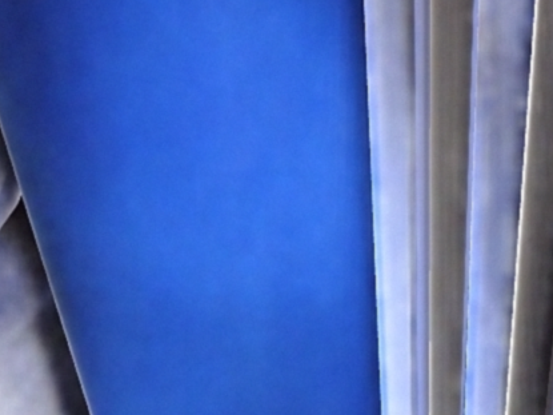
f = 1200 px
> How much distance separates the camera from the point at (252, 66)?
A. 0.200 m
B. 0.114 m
B
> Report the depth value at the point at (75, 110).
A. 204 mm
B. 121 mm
B
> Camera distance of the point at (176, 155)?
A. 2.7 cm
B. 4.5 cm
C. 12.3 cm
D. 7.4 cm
C
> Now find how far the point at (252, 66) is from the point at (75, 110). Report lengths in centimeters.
2.0 cm
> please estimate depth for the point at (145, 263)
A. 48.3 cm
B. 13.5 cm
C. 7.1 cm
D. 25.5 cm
B
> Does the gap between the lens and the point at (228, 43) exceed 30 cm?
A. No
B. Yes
A
